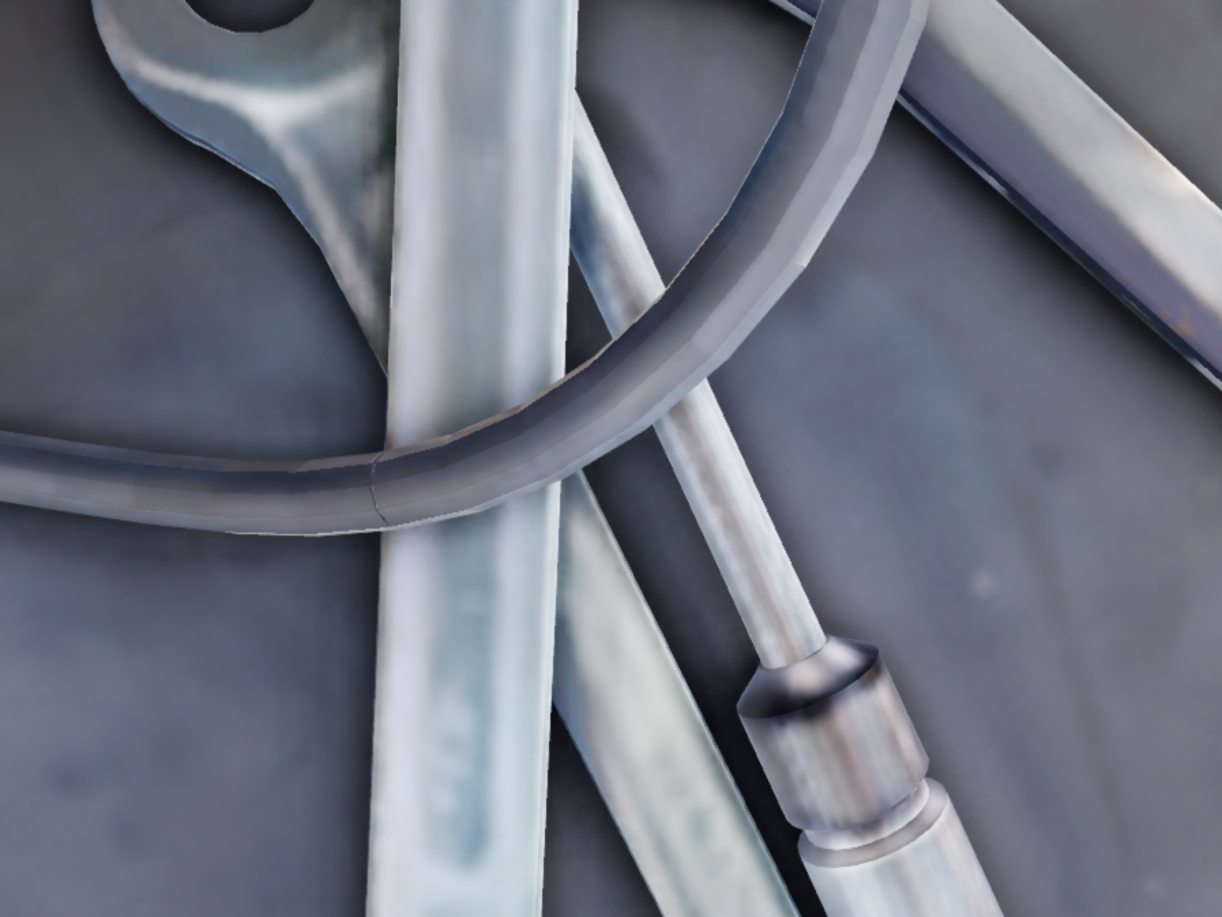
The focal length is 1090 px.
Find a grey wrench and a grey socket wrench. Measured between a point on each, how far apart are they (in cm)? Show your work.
Grey wrench: at (1045, 131), depth ≈ 11.4 cm
Grey socket wrench: at (819, 731), depth ≈ 10.3 cm
Offset in the image plane ≈ 6.5 cm
Depth offset = 11.4 - 10.3 = 1.1 cm
Straight-line distance = sqrt(offset in the image plane^2 + depth offset^2) = sqrt(6.5^2 + 1.1^2) = 6.6 cm
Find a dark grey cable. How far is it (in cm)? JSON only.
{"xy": [545, 442], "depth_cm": 8.4}
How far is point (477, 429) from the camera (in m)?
0.09
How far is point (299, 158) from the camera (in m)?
0.11
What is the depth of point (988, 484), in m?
0.12
